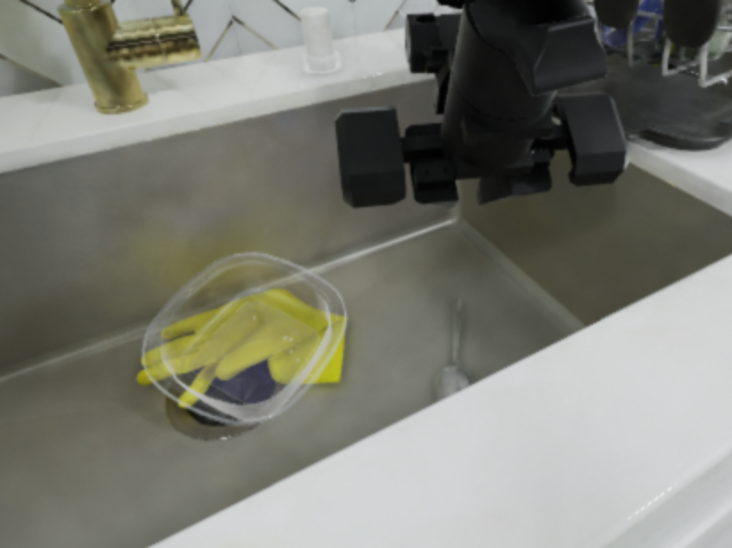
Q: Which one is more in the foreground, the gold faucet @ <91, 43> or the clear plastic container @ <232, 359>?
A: The gold faucet.
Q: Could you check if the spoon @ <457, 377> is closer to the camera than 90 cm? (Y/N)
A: Y.
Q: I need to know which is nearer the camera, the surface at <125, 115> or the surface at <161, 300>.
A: The surface at <125, 115>.
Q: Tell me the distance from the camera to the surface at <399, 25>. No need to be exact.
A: 71 cm.
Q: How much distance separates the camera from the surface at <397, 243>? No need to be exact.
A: 72 cm.
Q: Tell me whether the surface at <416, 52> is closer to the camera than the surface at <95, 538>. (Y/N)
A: Y.
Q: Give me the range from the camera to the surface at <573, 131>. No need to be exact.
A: 32 cm.
